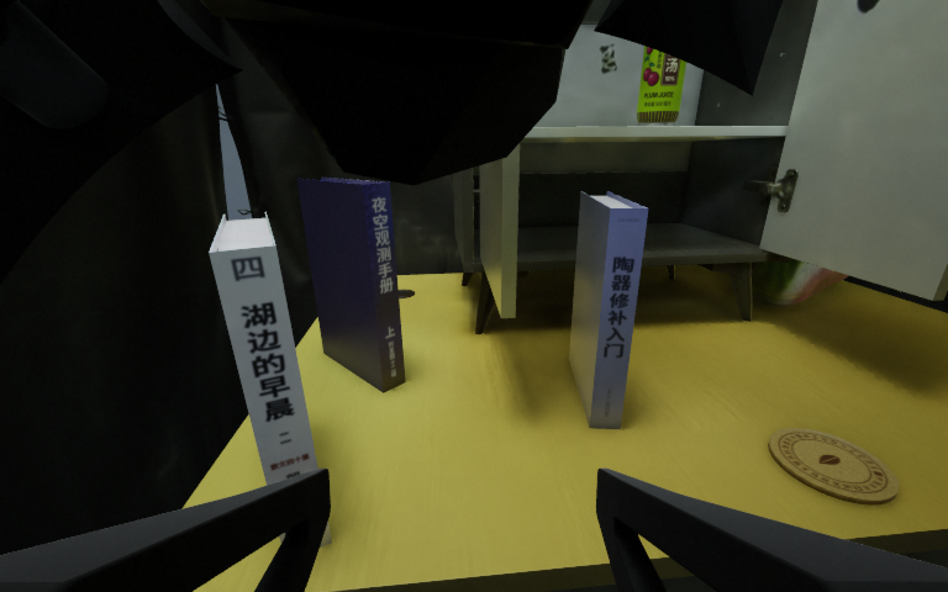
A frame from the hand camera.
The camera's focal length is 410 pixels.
[request] Gripper-to-grey blue book @ 602,279 alignment offset, please.
(A) right: 132 millimetres / down: 34 millimetres
(B) left: 132 millimetres / down: 34 millimetres
(C) left: 132 millimetres / up: 34 millimetres
(D) right: 132 millimetres / up: 34 millimetres
[reply] D
[request] Please estimate how far the grey blue book @ 602,279 lies ahead of the gripper tips along its pointing axis.
(A) 297 millimetres
(B) 142 millimetres
(C) 68 millimetres
[reply] A
[request] my fingertips and the dark blue book @ 370,339, less than 900 millimetres apart?
(A) Yes
(B) No
[reply] A
[request] Where does the white book @ 252,284 lie vertically with respect to the gripper's line of approach, according to the wrist camera?
(A) down: 46 millimetres
(B) up: 46 millimetres
[reply] B
[request] What depth does the camera see the white book @ 252,284 at?
(A) 466 millimetres
(B) 875 millimetres
(C) 132 millimetres
(D) 248 millimetres
[reply] D
